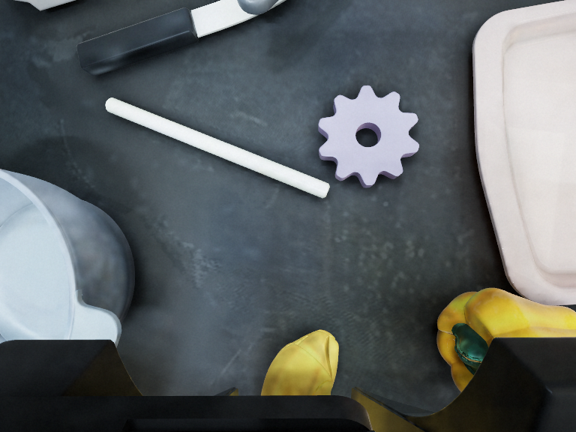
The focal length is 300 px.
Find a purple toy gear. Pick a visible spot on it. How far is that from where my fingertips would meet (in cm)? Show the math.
Where the fingertips would meet: at (294, 395), depth ≈ 14.3 cm
Purple toy gear: at (361, 116), depth ≈ 15.8 cm
Ahead = object depth − fingertip depth = 15.8 − 14.3 = 1.5 cm
Right of the fingertips ≈ 3.6 cm
Down from the fingertips ≈ -14.0 cm
Total distance = √(ahead² + right² + down²) = √(1.5² + 3.6² + (-14.0)²) = 14.5 cm
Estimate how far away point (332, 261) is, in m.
0.17
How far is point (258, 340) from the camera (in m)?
0.17
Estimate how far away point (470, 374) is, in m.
0.13
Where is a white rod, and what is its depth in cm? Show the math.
Pixel: (303, 181)
Edges: (105, 103), (327, 191)
Apparent size = √((327 − 105)² + (191 − 103)²) = 239 px
Actual size ≈ 13.9 cm
Depth = focal length × actual size / apparent size = 300 × 13.9 / 239 = 17.4 cm
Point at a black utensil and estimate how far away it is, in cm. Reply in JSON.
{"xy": [101, 47], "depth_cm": 17.2}
